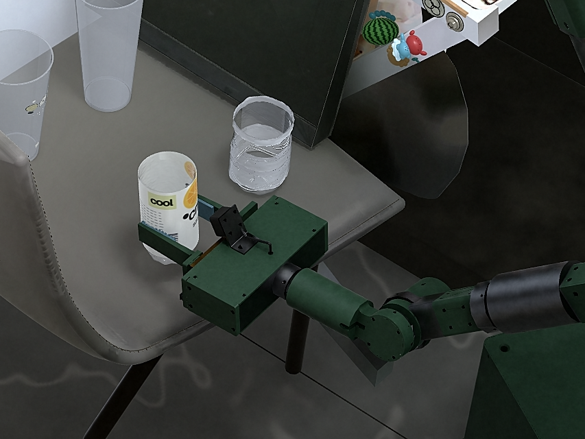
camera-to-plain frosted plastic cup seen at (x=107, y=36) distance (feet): 8
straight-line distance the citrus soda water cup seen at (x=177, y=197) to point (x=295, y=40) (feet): 1
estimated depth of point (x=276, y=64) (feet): 9
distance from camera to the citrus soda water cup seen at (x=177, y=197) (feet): 8
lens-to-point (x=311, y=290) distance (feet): 8
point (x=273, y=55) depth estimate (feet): 9
